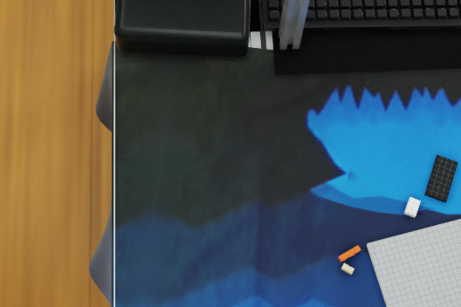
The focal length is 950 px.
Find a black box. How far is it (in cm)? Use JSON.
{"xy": [220, 18], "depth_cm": 139.9}
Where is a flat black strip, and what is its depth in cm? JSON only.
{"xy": [433, 49], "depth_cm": 146.0}
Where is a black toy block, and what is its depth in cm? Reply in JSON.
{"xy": [433, 190], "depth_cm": 136.3}
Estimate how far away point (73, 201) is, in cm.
212.5
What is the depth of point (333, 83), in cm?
143.9
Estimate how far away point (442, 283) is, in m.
1.309
